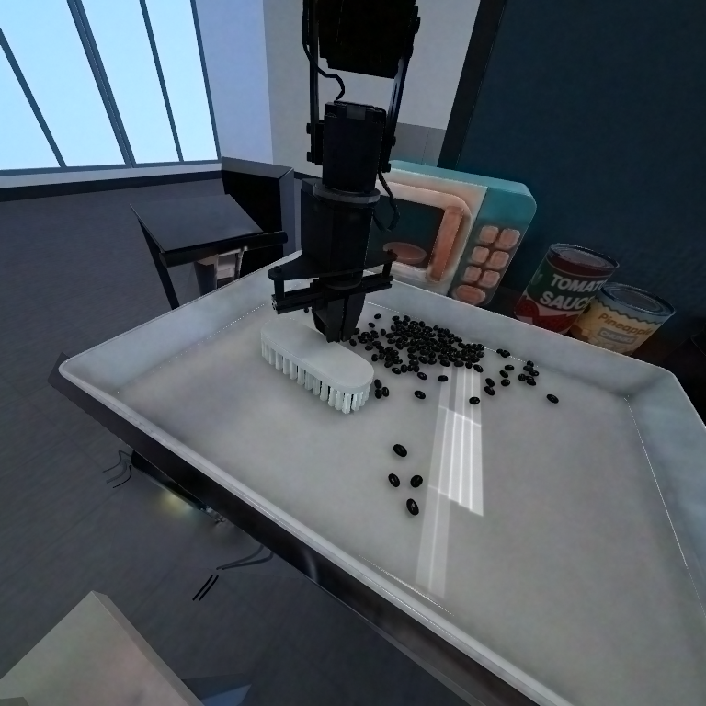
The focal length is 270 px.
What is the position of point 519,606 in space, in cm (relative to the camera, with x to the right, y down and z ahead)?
(7.9, 12.0, 12.9)

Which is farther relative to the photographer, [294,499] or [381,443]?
[381,443]

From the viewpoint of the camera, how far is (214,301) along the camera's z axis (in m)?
0.246

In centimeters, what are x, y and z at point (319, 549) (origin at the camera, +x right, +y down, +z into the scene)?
(-1.4, 7.9, 11.0)

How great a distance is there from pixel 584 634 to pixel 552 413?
140 mm

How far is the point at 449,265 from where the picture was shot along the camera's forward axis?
0.327 meters

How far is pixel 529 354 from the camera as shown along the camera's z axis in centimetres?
27.1

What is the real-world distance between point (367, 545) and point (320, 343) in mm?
135

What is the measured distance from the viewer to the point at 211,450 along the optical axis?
0.169m

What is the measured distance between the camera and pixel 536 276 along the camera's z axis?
311 mm

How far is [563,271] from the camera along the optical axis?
28.1 cm

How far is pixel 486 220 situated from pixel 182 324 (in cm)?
31.4

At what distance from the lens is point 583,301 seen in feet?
0.952

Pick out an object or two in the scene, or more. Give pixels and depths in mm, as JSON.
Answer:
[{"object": "tomato sauce can", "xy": [563, 301], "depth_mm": 293}, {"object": "white brush", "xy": [301, 351], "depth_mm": 205}, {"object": "furniture", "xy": [207, 267], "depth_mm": 692}]

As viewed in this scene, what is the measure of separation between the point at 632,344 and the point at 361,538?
0.338 meters

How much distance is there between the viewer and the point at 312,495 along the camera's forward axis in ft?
0.511

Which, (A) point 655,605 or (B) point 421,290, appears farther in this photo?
(B) point 421,290

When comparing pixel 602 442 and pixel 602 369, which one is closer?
pixel 602 442
